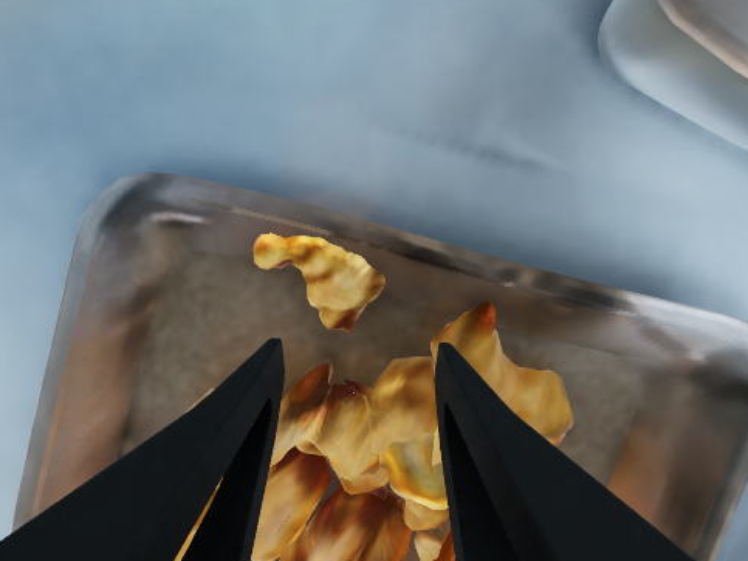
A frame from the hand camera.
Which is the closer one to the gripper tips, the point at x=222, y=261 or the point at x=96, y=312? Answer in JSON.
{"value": "point at x=222, y=261"}
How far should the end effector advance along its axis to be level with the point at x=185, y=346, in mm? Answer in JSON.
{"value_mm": 37}
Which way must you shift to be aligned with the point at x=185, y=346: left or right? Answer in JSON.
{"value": "left"}
